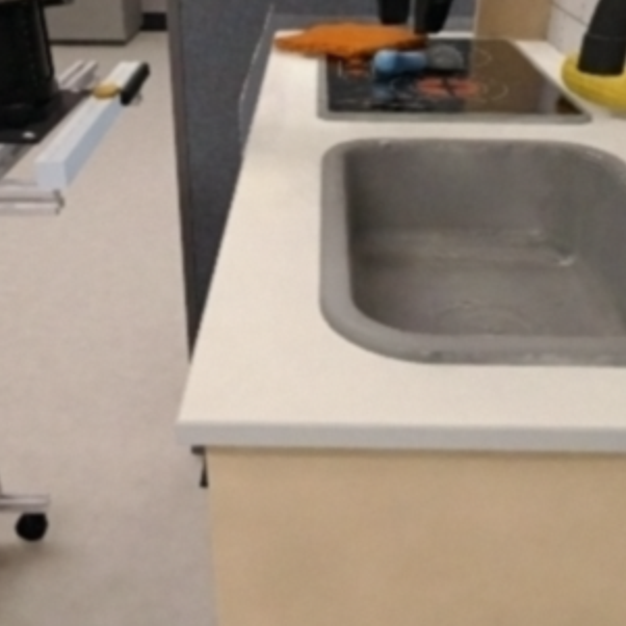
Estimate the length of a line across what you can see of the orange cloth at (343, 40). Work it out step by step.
Physical span ≈ 12.2 cm
Edges: (285, 35), (411, 47)
Apparent span = √((411 − 285)² + (47 − 35)²) = 127 px
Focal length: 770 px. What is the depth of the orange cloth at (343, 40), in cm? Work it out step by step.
Depth = focal length × physical span / apparent span = 770 × 12.2 / 127 = 74.0 cm
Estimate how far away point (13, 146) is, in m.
0.557
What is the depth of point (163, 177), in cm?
231.8
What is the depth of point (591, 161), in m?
0.463
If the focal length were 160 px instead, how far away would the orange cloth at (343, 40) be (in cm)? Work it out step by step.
Depth = focal length × physical span / apparent span = 160 × 12.2 / 127 = 15.4 cm
